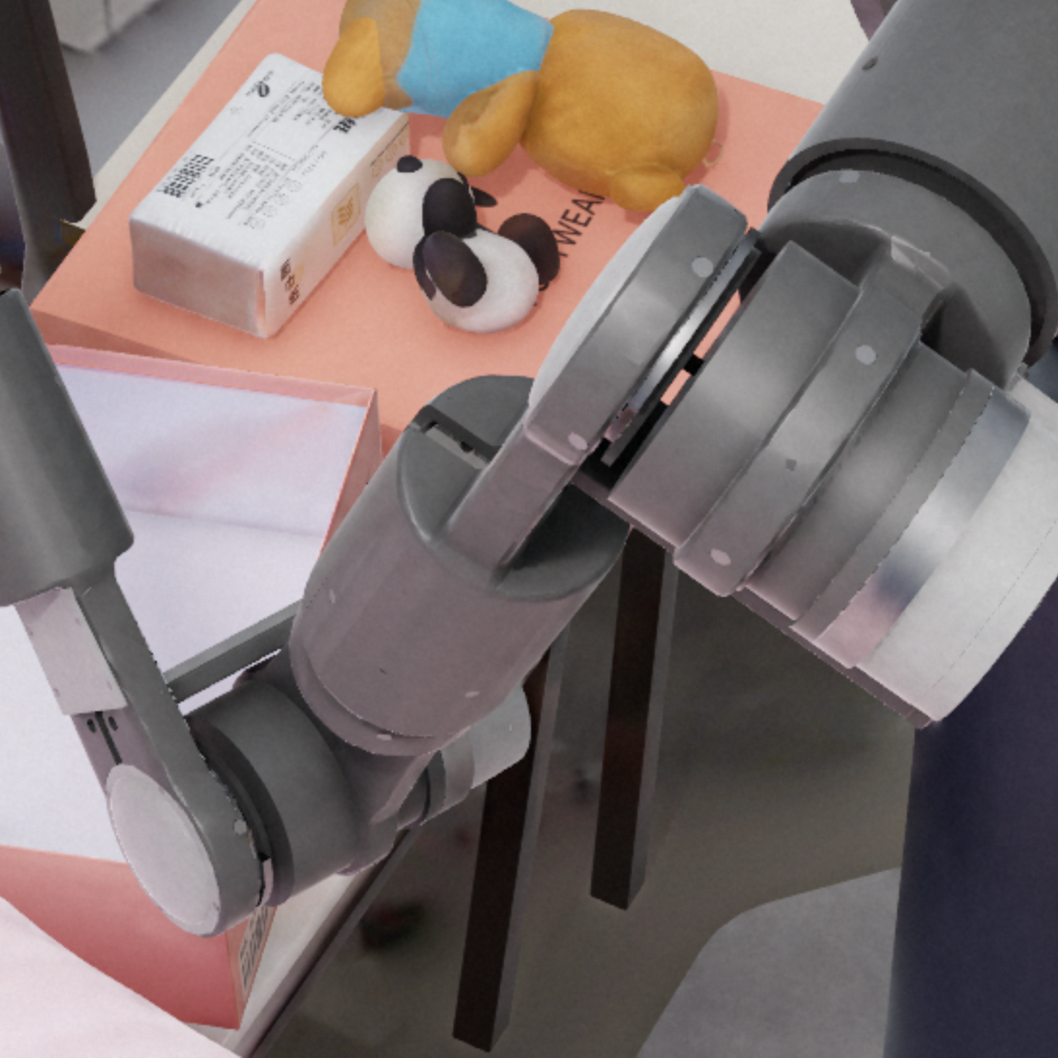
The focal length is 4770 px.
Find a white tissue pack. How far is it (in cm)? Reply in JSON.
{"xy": [278, 169], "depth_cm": 237.3}
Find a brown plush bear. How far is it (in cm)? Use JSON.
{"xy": [582, 128], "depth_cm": 238.4}
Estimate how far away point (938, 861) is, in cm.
214.2
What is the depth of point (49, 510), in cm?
168.8
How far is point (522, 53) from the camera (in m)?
2.39
